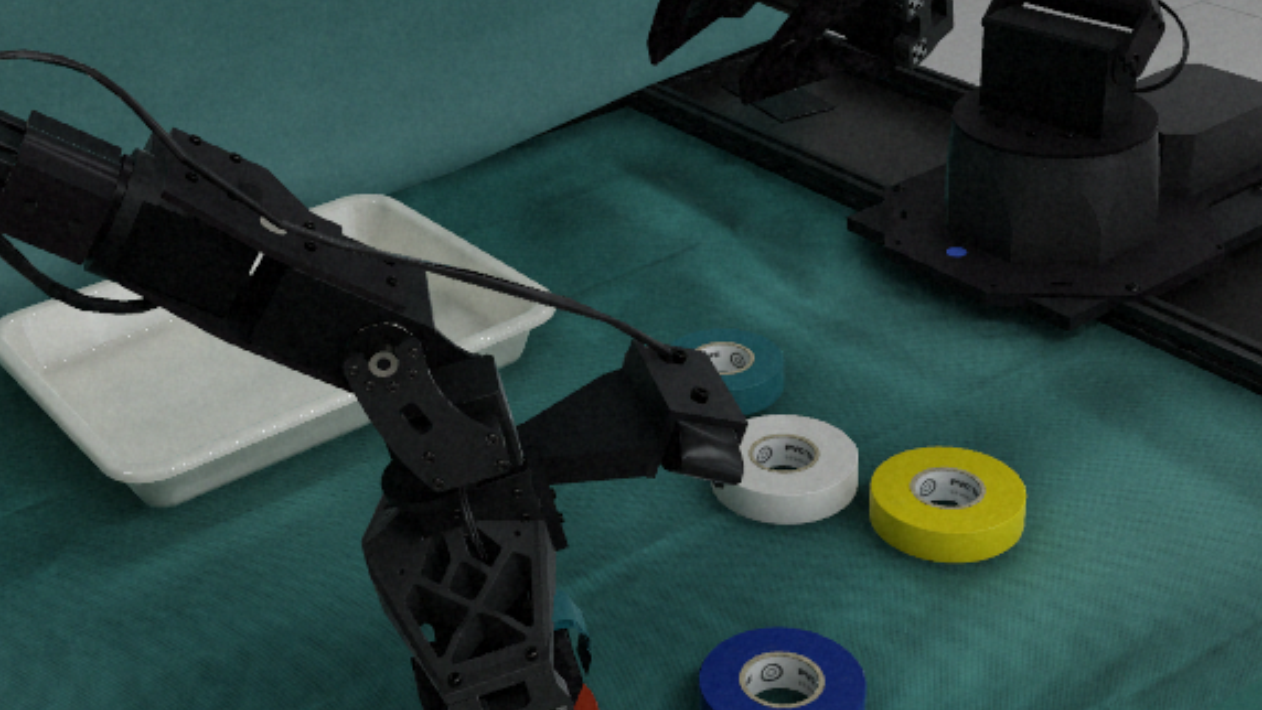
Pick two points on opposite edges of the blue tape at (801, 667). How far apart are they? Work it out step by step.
Physical span ≈ 7.1 cm
Opposite edges: (699, 697), (864, 697)
Span in the image = 864 - 699 = 165 px
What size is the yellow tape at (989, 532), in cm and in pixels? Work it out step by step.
Physical span ≈ 7.6 cm
Opposite edges: (869, 504), (1025, 504)
Span in the image = 1025 - 869 = 156 px
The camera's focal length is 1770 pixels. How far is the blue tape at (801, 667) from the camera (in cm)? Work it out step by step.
Distance = focal length × physical span / span in the image = 1770 × 7.1 / 165 = 76.2 cm
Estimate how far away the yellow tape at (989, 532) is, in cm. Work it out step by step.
Distance = focal length × physical span / span in the image = 1770 × 7.6 / 156 = 86.2 cm
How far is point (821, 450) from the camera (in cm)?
93.7
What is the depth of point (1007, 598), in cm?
85.1
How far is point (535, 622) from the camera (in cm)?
64.4
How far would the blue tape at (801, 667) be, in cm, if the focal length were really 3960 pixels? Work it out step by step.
Distance = focal length × physical span / span in the image = 3960 × 7.1 / 165 = 170.4 cm
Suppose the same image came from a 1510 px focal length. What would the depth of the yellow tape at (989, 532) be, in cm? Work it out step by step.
Distance = focal length × physical span / span in the image = 1510 × 7.6 / 156 = 73.6 cm
